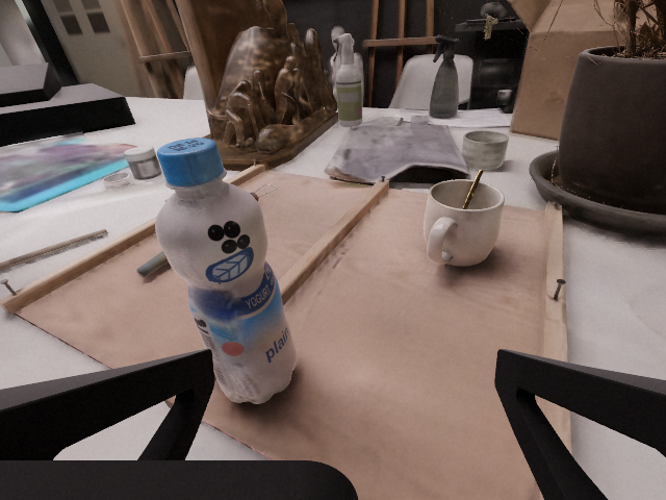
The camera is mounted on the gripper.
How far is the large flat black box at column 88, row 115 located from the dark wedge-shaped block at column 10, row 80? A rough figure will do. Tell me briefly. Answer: Close to 0.35 m.
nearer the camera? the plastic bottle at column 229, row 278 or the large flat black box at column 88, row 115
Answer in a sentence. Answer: The plastic bottle is closer to the camera.
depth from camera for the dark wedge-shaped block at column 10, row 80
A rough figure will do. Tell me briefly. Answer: Estimated at 1.18 m.
